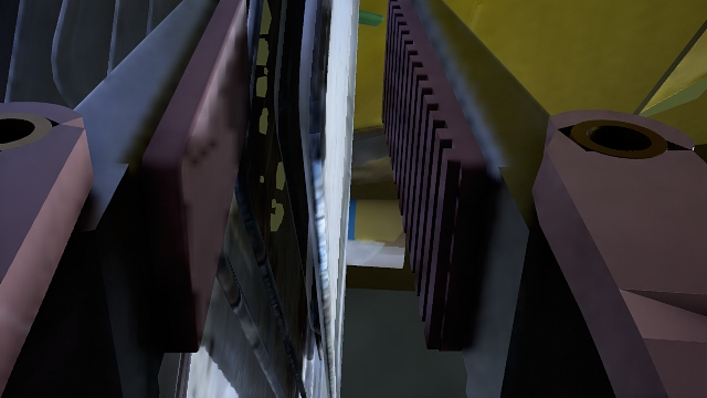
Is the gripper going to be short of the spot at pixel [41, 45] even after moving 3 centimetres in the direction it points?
yep
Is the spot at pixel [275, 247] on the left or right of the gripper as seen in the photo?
left
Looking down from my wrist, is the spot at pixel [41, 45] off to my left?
yep
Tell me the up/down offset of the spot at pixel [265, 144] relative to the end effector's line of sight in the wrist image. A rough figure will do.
5 centimetres down
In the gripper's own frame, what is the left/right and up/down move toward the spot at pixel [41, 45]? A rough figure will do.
7 centimetres left and 2 centimetres down
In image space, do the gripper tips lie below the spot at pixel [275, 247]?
nope
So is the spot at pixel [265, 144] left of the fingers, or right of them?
left
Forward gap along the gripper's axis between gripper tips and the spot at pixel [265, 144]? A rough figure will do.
8 centimetres
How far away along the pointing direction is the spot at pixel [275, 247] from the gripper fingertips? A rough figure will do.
10 centimetres
